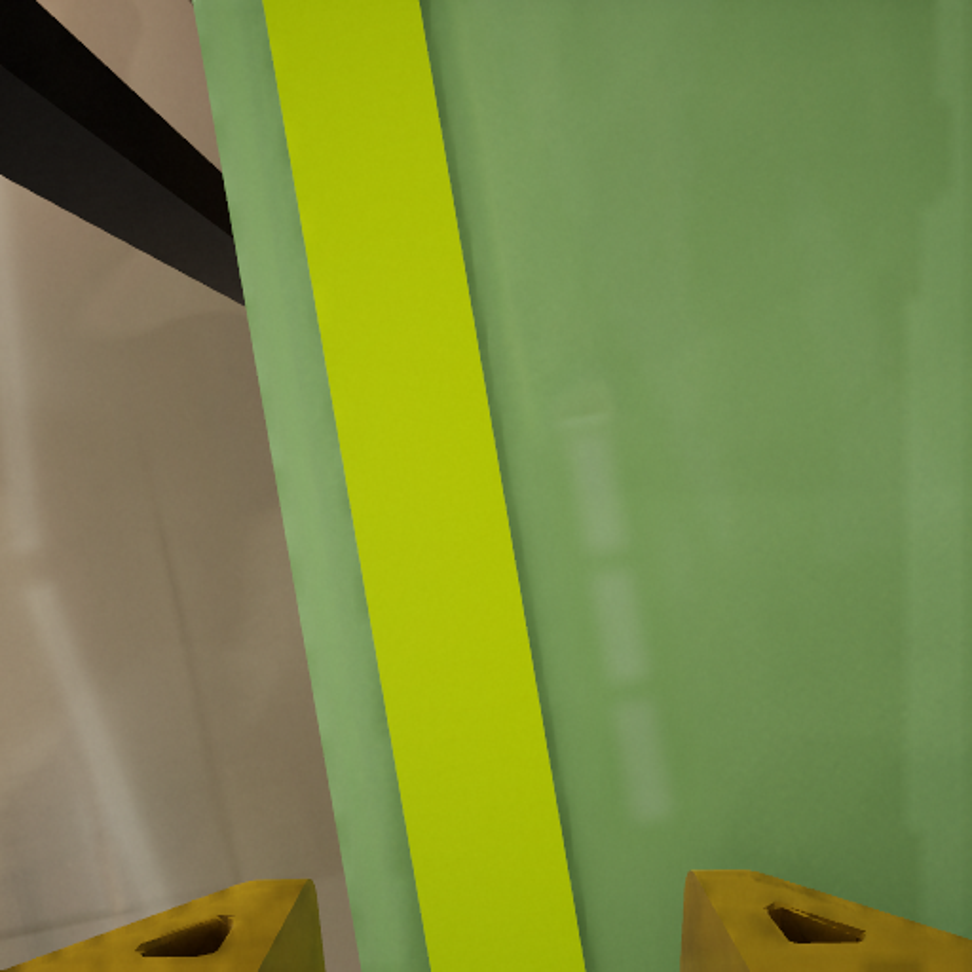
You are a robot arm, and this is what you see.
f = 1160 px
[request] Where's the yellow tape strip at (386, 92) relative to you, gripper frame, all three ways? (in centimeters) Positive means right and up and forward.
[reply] (-1.3, 5.7, 7.3)
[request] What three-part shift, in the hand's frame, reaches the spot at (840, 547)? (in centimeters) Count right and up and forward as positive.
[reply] (4.1, 0.8, 5.1)
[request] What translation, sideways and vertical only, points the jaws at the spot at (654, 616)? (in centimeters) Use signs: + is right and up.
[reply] (1.9, 0.0)
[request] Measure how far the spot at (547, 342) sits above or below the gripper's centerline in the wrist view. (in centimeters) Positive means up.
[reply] 3.0
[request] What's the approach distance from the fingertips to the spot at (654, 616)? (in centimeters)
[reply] 4.9
